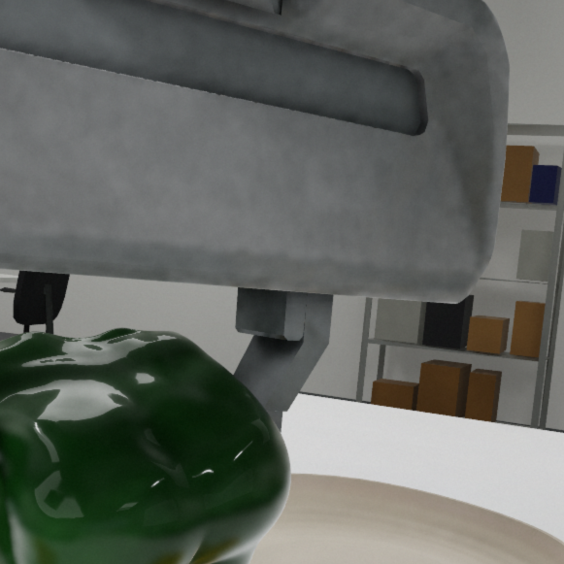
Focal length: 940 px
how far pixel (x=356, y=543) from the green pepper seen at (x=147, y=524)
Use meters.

0.409 meters.

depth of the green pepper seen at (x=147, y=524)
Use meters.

0.155 meters.

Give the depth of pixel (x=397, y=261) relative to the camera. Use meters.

0.226 meters.

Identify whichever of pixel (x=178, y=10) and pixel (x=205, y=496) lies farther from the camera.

Pixel (x=178, y=10).

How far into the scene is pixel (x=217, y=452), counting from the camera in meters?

0.170 meters.

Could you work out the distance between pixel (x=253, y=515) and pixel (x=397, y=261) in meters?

0.081 meters.

